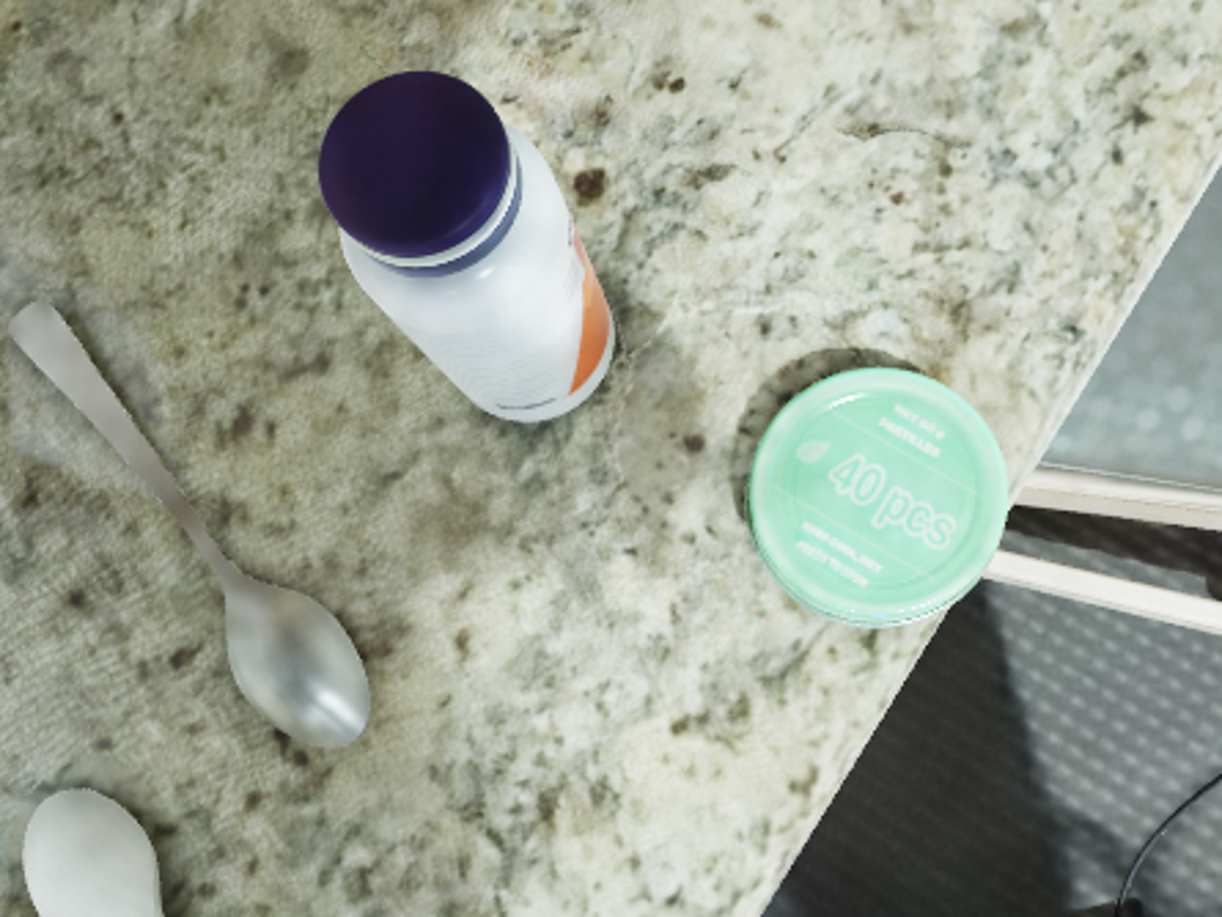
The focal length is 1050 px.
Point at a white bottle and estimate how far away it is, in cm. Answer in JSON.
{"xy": [550, 350], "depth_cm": 26.5}
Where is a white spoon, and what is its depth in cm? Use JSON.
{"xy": [64, 844], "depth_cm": 29.3}
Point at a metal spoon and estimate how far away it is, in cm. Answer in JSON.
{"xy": [275, 632], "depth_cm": 29.6}
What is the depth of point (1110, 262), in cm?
30.2
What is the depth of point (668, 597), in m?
0.299
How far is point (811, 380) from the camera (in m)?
0.305
